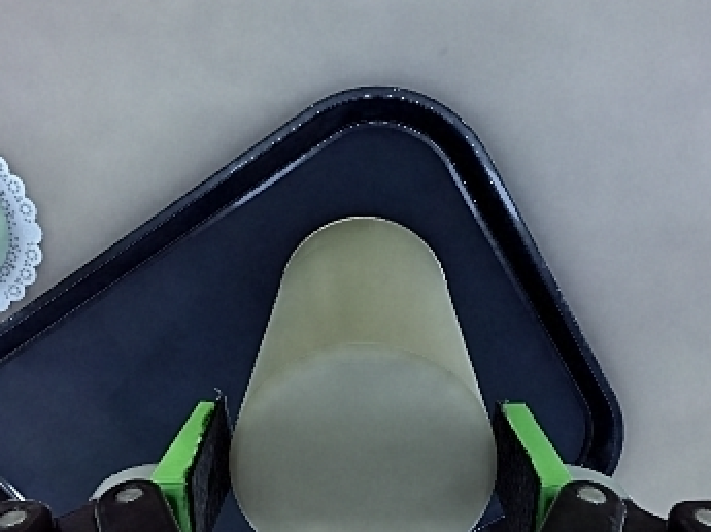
the surface at (x=520, y=15) offset from fingertips along pointing direction ... 14 cm
the surface at (x=149, y=85) forward separation from the fingertips along the gripper's pointing direction ... 14 cm
wrist-cam gripper alignment to the surface at (x=149, y=85) ... 10 cm left, 11 cm up
left or right from the gripper to the surface at (x=520, y=15) ... right
